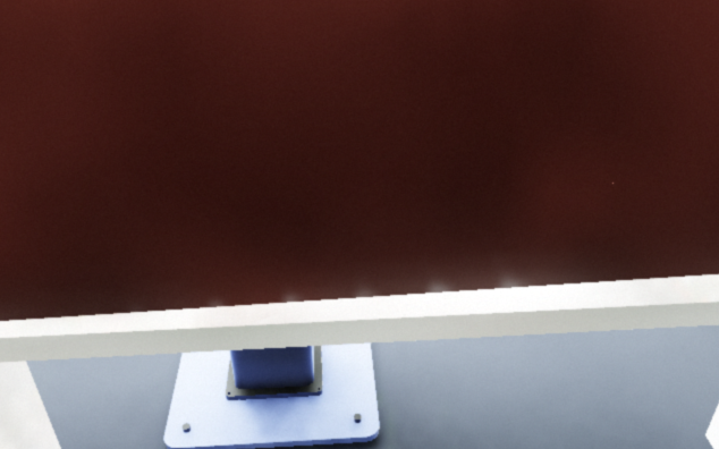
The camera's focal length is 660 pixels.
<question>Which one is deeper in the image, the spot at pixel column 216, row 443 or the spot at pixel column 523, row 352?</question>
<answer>The spot at pixel column 523, row 352</answer>
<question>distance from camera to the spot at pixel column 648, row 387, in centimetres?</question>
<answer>Approximately 143 centimeters</answer>
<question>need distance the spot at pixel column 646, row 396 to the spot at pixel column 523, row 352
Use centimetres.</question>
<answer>Approximately 27 centimeters</answer>
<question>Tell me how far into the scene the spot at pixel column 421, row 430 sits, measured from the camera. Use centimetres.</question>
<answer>Approximately 134 centimeters</answer>
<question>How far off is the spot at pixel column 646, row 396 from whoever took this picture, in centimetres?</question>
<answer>Approximately 141 centimeters</answer>
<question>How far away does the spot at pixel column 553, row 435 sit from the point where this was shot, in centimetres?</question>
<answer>Approximately 133 centimeters</answer>
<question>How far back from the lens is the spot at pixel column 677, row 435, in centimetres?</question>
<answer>Approximately 132 centimeters</answer>
